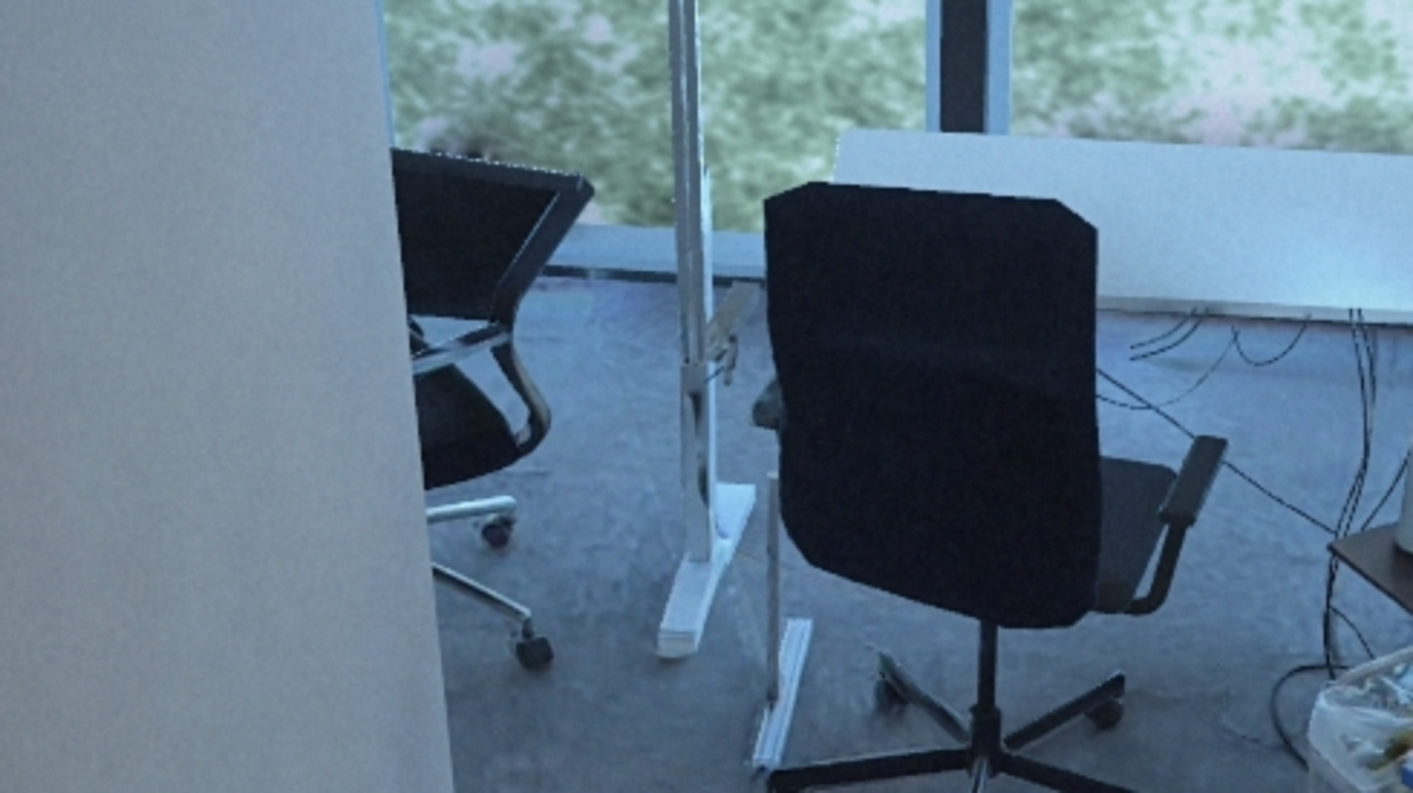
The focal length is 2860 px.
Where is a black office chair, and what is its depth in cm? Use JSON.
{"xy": [927, 471], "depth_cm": 399.2}
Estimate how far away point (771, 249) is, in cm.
387.1
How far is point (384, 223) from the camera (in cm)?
296.2
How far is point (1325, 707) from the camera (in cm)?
400.3
